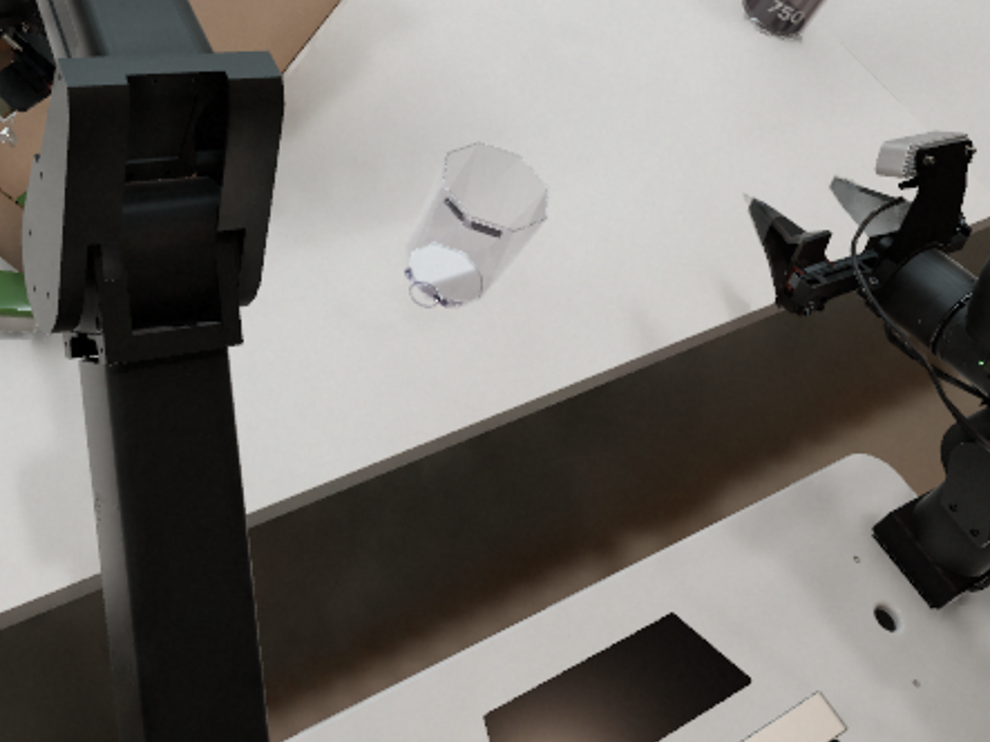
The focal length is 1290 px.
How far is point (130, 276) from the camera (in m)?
0.494
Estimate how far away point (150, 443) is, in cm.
50.0
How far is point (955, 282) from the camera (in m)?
0.855
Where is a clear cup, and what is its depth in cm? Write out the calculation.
Position in the image: (452, 253)
Opposite edges: (442, 306), (511, 152)
Apparent span = √((511 - 442)² + (306 - 152)²) = 169 px
Actual span ≈ 12.0 cm
Distance from the camera = focal length · actual span / apparent span = 1290 · 12.0 / 169 = 91.6 cm
